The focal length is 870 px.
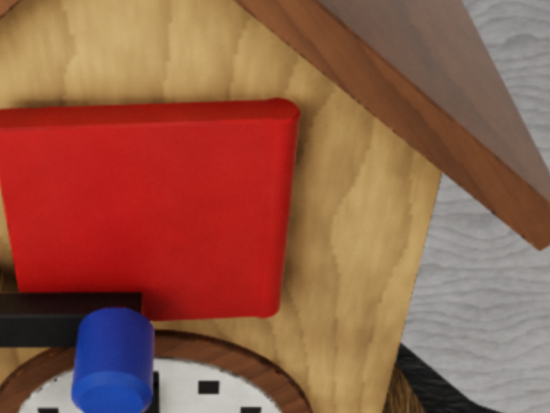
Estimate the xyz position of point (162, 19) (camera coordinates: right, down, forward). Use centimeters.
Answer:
(-1.1, -1.9, 8.6)

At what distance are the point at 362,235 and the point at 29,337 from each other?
1.66 inches

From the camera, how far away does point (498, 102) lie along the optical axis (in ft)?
0.35

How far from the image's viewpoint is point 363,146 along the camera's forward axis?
0.324 ft

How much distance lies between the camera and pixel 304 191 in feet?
0.34

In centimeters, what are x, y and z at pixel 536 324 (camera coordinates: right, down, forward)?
(12.5, 5.7, 43.4)

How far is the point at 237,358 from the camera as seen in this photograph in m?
0.12

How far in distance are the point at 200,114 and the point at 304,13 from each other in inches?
0.70

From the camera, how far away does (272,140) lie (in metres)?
0.09

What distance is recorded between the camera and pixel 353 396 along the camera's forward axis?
0.427 ft

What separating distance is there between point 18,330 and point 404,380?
53 millimetres

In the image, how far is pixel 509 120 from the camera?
0.351ft

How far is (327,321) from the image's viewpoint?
11.9 cm

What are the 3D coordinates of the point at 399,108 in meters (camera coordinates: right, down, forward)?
(0.012, -0.010, 0.086)

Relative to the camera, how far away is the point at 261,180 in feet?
0.31
